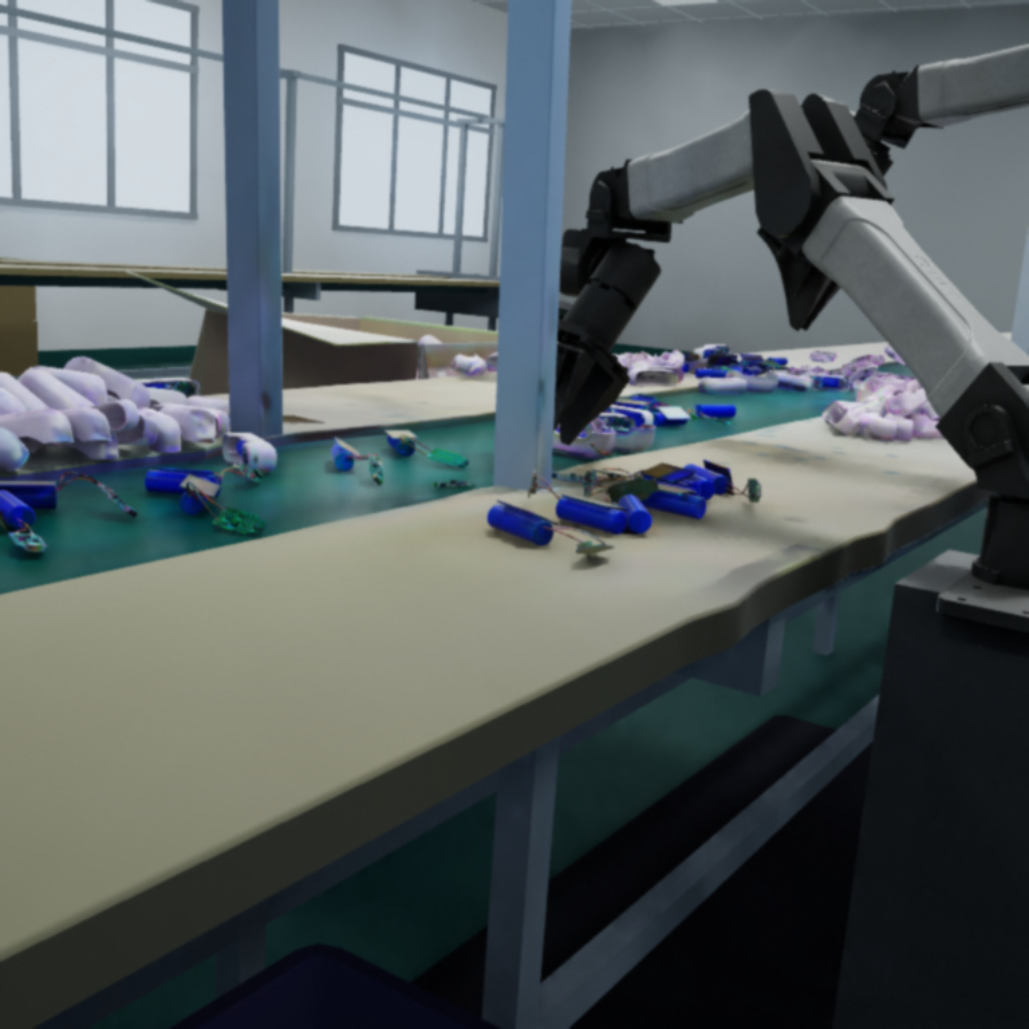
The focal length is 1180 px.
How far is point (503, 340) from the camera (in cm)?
102.4
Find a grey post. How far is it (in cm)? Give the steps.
Location: (539, 216)
Endpoints: (501, 243), (561, 245)
Size in pixels = sqrt((561 - 501)^2 + (245 - 243)^2) = 60 px
True size: about 5.2 cm
Distance = focal length * true size / size in pixels = 1180 * 5.2 / 60 = 102.3 cm
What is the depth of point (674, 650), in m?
0.69
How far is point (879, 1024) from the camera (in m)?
0.87
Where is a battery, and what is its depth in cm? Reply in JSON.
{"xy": [713, 470], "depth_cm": 109.9}
